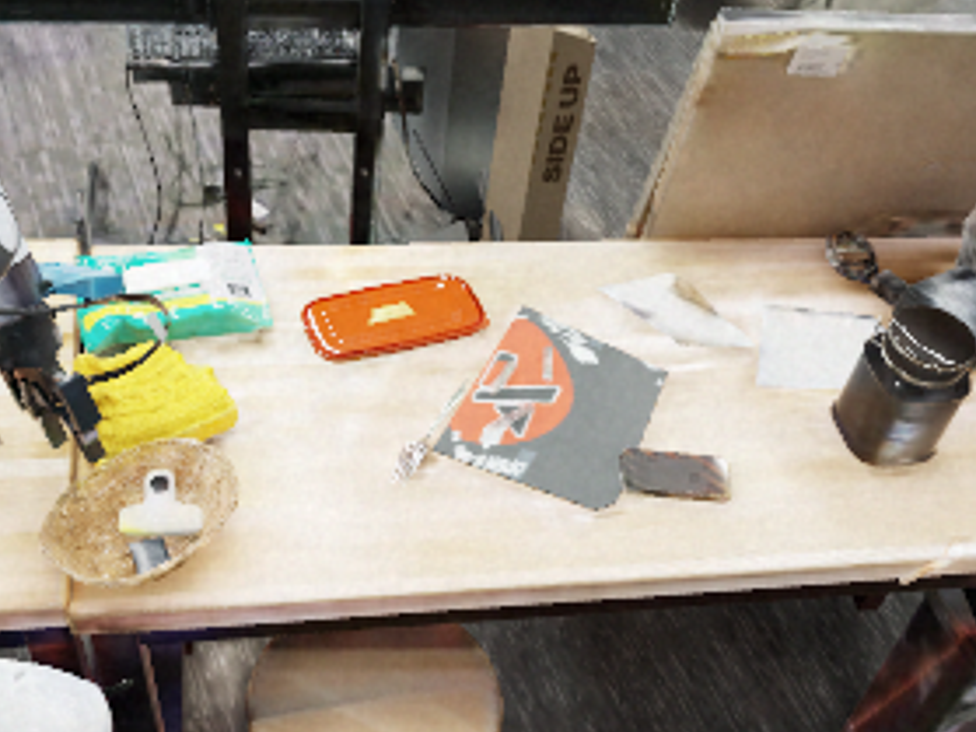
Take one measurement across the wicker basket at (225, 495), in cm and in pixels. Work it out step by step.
True span ~ 22.0 cm
Edges: (59, 569), (227, 457)
Span in pixels = sqrt((227 - 59)**2 + (569 - 457)**2) = 202 px
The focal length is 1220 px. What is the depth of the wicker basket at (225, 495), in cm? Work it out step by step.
Depth = focal length * true span / span in pixels = 1220 * 22.0 / 202 = 132.9 cm
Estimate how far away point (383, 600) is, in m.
1.364
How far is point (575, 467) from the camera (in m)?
1.502
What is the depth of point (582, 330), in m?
1.663
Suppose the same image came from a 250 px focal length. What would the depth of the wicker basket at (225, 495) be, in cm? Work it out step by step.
Depth = focal length * true span / span in pixels = 250 * 22.0 / 202 = 27.2 cm
